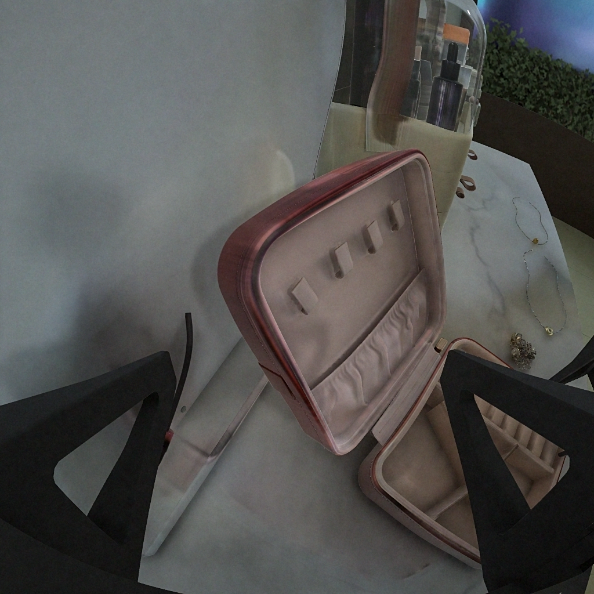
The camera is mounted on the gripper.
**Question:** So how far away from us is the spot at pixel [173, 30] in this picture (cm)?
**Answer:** 7.9 cm.

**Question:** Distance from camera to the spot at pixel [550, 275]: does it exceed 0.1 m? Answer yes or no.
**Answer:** Yes.

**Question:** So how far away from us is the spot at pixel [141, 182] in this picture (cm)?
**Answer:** 10.4 cm.

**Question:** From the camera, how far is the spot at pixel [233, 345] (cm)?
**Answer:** 23.7 cm.

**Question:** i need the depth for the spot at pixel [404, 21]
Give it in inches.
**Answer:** 7.1 in.

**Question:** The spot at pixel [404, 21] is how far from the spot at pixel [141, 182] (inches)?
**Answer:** 10.4 in.

